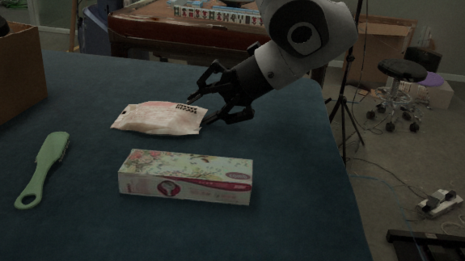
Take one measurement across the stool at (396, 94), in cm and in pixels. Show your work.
Actual size ≈ 53.0 cm
Edge pixels: (391, 131), (402, 59)
Size in pixels = √((402 - 391)² + (131 - 59)²) = 73 px
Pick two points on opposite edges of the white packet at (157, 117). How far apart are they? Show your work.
Actual size ≈ 16.6 cm
Edge pixels: (120, 114), (200, 122)
Size in pixels = √((200 - 120)² + (122 - 114)²) = 80 px
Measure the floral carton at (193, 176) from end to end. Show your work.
Actual size ≈ 19.1 cm
Edge pixels: (119, 170), (252, 182)
Size in pixels = √((252 - 119)² + (182 - 170)²) = 134 px
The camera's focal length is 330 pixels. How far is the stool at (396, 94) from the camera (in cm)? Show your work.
Depth = focal length × actual size / size in pixels = 330 × 53.0 / 73 = 239.6 cm
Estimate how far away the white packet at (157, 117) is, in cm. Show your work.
Depth = focal length × actual size / size in pixels = 330 × 16.6 / 80 = 68.5 cm
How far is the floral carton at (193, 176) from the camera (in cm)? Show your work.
Depth = focal length × actual size / size in pixels = 330 × 19.1 / 134 = 47.0 cm
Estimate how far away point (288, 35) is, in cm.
49.6
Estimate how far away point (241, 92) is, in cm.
63.9
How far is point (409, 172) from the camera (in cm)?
193.6
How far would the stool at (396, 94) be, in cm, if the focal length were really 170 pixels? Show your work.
Depth = focal length × actual size / size in pixels = 170 × 53.0 / 73 = 123.4 cm
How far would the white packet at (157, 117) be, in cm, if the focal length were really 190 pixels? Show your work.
Depth = focal length × actual size / size in pixels = 190 × 16.6 / 80 = 39.4 cm
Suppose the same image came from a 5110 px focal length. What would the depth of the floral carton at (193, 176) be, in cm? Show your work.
Depth = focal length × actual size / size in pixels = 5110 × 19.1 / 134 = 728.4 cm
